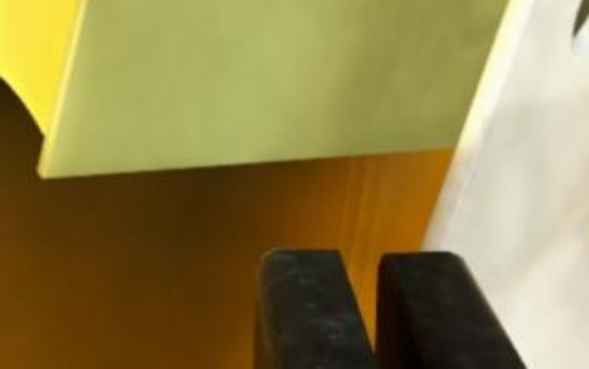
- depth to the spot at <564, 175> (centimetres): 26.5
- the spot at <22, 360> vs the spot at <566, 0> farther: spot at <22, 360>
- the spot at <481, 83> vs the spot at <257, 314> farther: spot at <481, 83>
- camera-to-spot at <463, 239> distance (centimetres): 20.8
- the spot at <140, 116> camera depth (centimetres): 18.5
